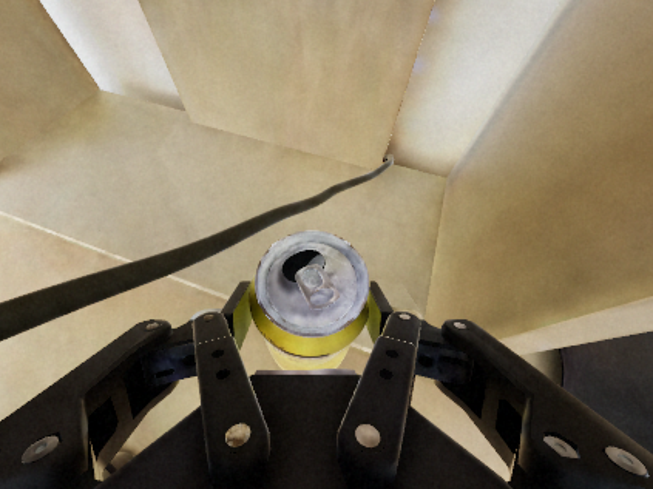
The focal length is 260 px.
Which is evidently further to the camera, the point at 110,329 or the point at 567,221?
the point at 110,329

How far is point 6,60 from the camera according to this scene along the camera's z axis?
0.310 m

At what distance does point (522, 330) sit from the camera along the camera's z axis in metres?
0.129

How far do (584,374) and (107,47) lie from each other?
71.0 cm

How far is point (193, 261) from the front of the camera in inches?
2.77

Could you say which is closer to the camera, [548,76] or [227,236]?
[227,236]

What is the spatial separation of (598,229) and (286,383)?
0.130 metres

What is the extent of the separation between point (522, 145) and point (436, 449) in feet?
0.677

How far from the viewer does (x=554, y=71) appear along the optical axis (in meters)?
0.180

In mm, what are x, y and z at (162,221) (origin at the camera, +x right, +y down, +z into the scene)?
(-200, -28, 303)

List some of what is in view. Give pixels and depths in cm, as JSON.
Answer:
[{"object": "yellow drink can", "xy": [292, 287], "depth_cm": 12.4}]

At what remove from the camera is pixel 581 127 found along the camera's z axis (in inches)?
5.41

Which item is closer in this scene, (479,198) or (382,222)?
(479,198)

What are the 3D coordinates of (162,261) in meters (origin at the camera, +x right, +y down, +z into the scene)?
(-0.041, 0.004, 0.063)

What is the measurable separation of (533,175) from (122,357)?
0.219 meters

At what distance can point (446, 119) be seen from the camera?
1.092 ft

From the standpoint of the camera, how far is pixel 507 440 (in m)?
0.077

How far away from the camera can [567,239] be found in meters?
0.122
